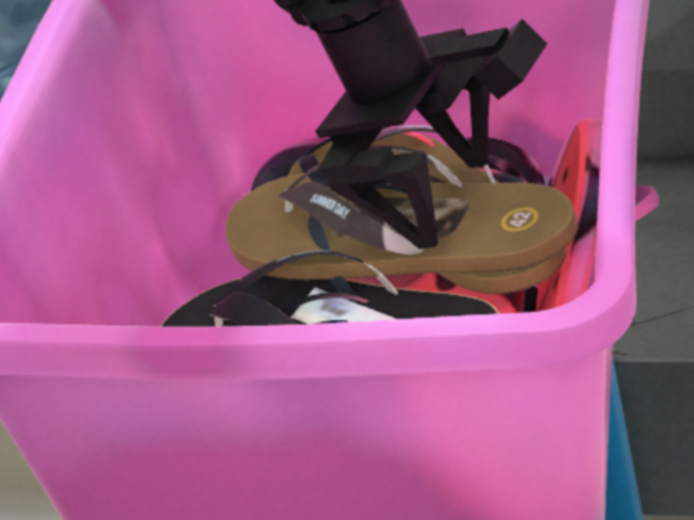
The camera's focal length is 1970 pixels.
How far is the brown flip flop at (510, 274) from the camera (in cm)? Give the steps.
Actual size ≈ 6.9 cm
Edge pixels: (458, 286), (561, 264)
Apparent size = √((561 − 458)² + (286 − 264)²) = 105 px
Depth = focal length × actual size ÷ apparent size = 1970 × 6.9 ÷ 105 = 129.5 cm
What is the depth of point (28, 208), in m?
1.224
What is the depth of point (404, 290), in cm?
131.2
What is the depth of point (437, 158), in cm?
140.8
